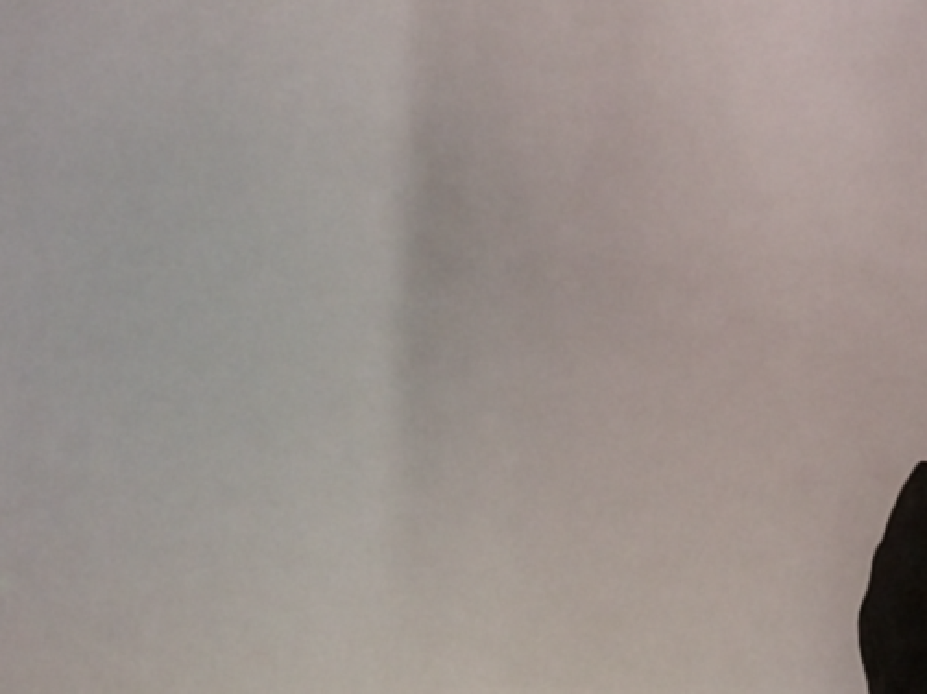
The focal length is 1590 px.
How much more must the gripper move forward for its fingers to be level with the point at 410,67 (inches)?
around 6.4 inches
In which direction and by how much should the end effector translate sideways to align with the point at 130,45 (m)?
left: 0.020 meters
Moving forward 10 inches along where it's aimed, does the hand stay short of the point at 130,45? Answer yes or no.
no
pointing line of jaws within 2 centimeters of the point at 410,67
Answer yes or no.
no
